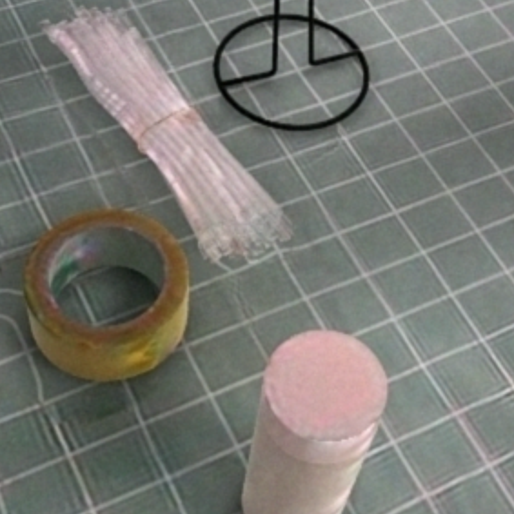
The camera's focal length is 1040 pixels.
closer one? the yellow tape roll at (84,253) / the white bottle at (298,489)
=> the white bottle
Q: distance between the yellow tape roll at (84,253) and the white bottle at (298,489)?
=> 0.245 m
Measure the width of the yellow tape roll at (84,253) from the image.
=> 0.103 m
